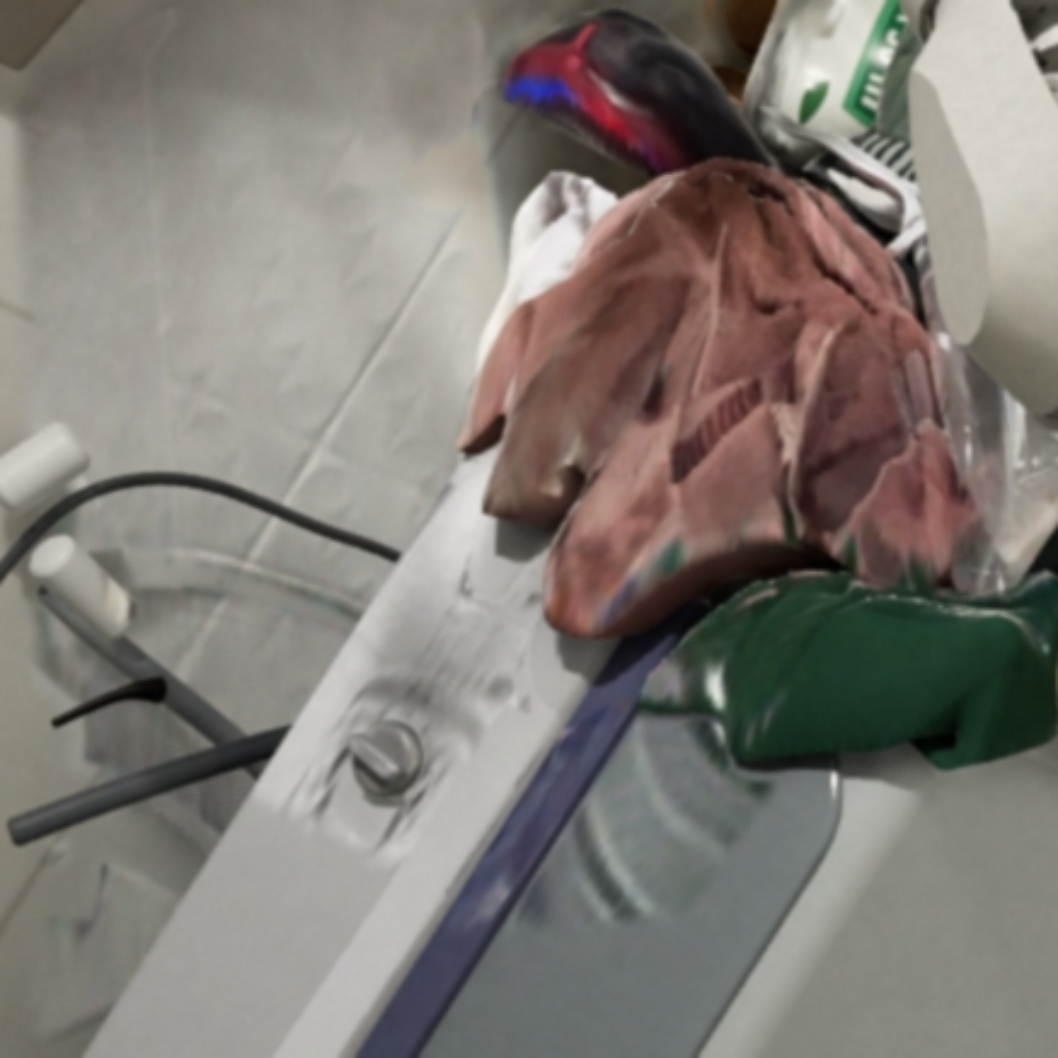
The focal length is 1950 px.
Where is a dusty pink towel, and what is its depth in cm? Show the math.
Position in the image: (662, 340)
Endpoints: (667, 174), (725, 583)
Apparent size = sqrt((725 - 667)^2 + (583 - 174)^2) = 413 px
Real size: about 22.8 cm
Distance = focal length * real size / apparent size = 1950 * 22.8 / 413 = 107.7 cm
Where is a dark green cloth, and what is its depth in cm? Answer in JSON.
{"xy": [899, 657], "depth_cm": 92.5}
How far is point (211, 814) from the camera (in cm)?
134.2
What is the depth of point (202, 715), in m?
1.247
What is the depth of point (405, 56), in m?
1.219
